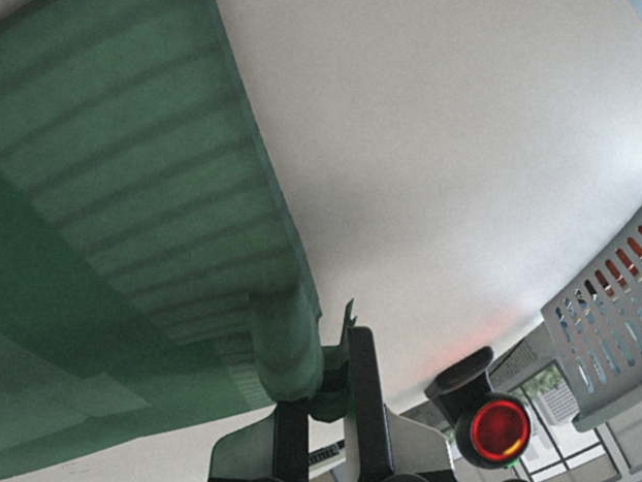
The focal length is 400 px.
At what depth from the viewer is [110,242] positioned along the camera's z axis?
5.4 centimetres

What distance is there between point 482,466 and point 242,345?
0.433 m

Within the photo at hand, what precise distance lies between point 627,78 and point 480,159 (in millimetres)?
79

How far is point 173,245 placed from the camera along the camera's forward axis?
2.35 inches

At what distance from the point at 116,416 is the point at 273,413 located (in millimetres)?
70

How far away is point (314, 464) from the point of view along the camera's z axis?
1.031 meters

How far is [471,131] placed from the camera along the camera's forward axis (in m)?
0.094

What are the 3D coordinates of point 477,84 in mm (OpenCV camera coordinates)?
(36, -36, 81)

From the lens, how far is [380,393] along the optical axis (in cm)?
7.7

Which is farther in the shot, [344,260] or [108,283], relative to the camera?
[344,260]

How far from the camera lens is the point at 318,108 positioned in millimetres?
69

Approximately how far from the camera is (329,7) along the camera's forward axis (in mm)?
54

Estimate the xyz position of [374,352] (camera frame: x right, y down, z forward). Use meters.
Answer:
(0.012, 0.025, 0.086)

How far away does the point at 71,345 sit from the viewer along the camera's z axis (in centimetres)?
6.9

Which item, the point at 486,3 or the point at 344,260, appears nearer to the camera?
the point at 486,3

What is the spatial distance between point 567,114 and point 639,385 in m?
0.366
